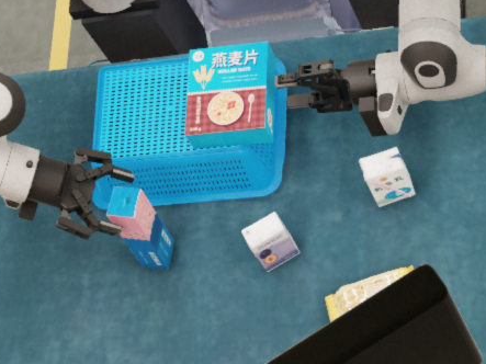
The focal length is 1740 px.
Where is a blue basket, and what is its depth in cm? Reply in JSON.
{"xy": [271, 178], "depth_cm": 295.9}
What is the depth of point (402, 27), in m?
2.725
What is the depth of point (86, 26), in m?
3.259
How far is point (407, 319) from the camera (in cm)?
155.4
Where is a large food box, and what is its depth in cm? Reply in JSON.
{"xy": [236, 107], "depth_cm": 286.7}
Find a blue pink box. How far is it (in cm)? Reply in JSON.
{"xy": [151, 230], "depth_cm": 286.3}
